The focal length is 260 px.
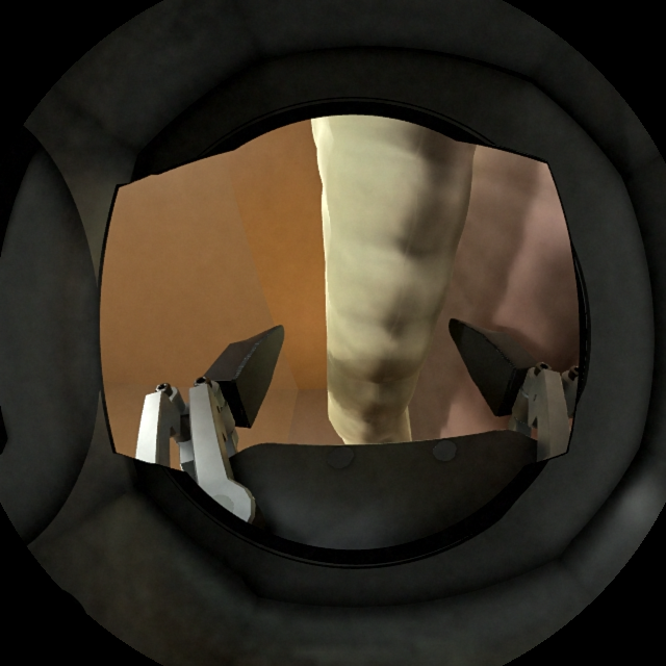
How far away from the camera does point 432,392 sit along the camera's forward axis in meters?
0.212

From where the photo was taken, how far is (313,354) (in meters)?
0.406

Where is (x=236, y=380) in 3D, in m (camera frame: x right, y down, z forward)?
(-0.029, 0.014, 0.074)

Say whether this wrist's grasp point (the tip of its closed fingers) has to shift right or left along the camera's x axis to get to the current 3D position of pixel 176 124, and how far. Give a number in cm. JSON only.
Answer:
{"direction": "left", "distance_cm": 2.9}

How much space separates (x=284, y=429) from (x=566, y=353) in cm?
40.3

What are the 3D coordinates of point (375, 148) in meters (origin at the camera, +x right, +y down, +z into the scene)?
(0.011, -0.046, 0.053)

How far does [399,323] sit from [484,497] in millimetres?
60

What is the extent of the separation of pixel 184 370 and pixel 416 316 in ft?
1.706

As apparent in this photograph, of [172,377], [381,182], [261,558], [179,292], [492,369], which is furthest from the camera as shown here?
[172,377]

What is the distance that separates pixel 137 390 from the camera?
51.6 cm

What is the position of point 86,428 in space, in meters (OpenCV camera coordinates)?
(-0.016, 0.006, 0.011)

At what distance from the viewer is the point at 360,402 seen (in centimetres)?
10.9

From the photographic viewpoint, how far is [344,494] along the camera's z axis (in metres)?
0.037

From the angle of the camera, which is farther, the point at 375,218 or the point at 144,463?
the point at 375,218

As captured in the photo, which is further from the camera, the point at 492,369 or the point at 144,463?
the point at 492,369

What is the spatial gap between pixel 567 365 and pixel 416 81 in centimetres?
10.5

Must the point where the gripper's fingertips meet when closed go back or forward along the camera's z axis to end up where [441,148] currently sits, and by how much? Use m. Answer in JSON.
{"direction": "back", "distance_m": 0.084}

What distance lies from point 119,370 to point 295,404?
19.94 inches

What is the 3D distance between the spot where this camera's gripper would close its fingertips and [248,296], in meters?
0.256

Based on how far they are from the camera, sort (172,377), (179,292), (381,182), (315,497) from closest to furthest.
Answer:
(315,497), (381,182), (179,292), (172,377)

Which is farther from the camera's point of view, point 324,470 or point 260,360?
point 260,360

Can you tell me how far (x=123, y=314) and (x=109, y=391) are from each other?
0.331 m

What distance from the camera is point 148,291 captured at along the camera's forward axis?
1.150 feet

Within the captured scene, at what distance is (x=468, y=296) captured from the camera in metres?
0.160

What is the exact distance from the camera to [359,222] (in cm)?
6.4

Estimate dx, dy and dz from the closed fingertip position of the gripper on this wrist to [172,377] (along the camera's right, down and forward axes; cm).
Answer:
(-37.6, 10.4, 35.7)

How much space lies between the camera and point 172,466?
35.1 cm
